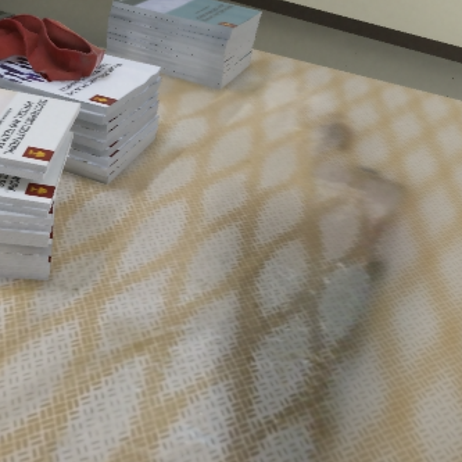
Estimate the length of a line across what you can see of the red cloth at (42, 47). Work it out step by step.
Physical size ≈ 8.6 cm
Opposite edges: (34, 69), (53, 19)
Size in the image = √((53 - 34)² + (69 - 19)²) = 53 px
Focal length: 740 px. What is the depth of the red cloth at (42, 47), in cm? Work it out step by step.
Depth = focal length · physical size / size in the image = 740 · 8.6 / 53 = 120.1 cm
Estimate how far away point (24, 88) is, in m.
1.116
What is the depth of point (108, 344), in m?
0.832
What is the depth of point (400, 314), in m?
0.962
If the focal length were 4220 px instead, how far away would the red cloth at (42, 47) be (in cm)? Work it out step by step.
Depth = focal length · physical size / size in the image = 4220 · 8.6 / 53 = 684.8 cm
